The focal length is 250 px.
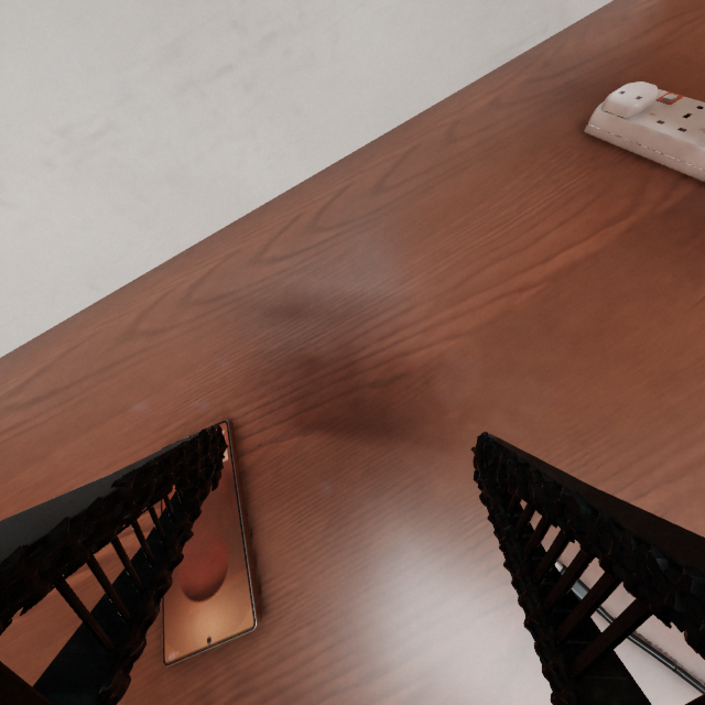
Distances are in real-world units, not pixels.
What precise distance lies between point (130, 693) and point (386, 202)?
1.763 feet

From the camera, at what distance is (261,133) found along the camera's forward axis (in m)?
0.324

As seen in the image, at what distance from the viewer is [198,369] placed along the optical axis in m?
0.293

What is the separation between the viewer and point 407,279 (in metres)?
0.285

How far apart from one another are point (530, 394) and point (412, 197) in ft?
0.928

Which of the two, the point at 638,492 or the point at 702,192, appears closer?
the point at 638,492

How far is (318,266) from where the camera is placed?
1.047ft

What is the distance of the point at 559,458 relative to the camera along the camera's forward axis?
19.4cm

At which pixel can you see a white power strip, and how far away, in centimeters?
(644, 133), 27.5 centimeters

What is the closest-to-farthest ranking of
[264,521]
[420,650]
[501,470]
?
1. [501,470]
2. [420,650]
3. [264,521]

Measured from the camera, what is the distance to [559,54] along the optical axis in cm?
39.3

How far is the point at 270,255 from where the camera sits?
344 millimetres

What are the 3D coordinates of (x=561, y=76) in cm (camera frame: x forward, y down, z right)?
(37.1, -41.5, 31.4)

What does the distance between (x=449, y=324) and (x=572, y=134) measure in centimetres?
32.3

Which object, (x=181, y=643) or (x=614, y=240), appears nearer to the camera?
(x=181, y=643)

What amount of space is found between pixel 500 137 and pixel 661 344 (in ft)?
1.079

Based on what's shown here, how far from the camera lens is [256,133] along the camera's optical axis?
1.053 feet

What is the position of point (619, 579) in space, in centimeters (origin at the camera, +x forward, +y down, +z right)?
(4.6, 4.3, 5.0)
